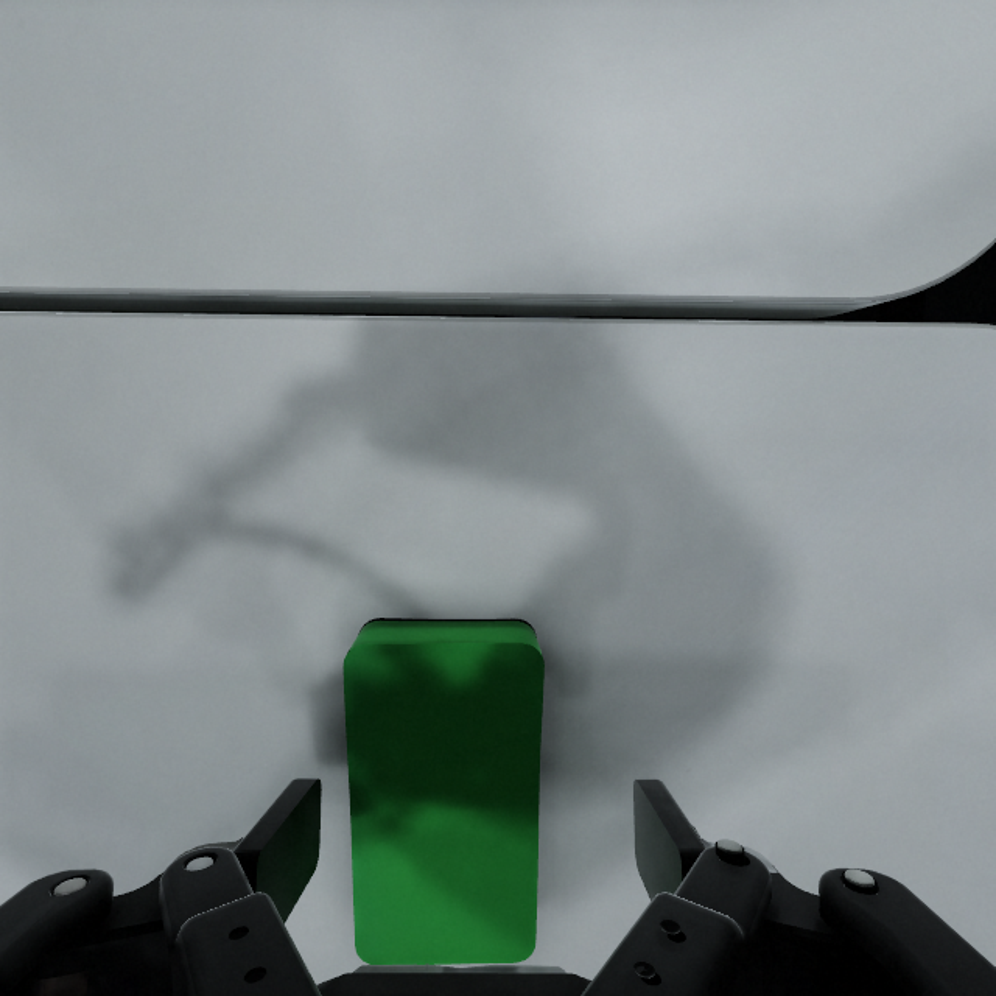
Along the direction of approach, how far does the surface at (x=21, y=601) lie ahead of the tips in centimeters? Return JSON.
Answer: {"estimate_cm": 0.9}
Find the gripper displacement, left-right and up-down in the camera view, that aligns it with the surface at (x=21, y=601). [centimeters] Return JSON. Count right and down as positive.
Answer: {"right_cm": -13.7, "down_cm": -5.2}
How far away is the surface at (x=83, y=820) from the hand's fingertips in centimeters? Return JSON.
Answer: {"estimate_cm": 13.3}
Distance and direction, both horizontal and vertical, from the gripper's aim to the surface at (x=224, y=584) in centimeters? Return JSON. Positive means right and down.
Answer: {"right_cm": -7.7, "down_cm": -5.7}
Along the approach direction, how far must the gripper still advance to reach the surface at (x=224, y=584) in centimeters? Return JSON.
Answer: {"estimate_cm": 1.0}
